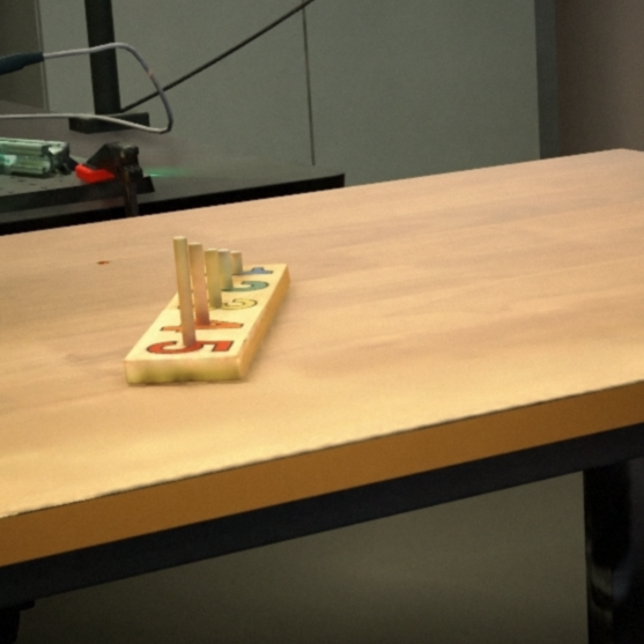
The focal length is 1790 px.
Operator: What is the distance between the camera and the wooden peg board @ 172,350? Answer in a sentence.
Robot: It's roughly 84.0 cm from the lens.
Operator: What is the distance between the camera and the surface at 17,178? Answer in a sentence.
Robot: It's roughly 143.0 cm from the lens.
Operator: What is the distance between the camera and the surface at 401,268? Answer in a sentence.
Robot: It's roughly 105.7 cm from the lens.
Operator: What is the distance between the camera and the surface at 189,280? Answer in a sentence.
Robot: It's roughly 84.2 cm from the lens.
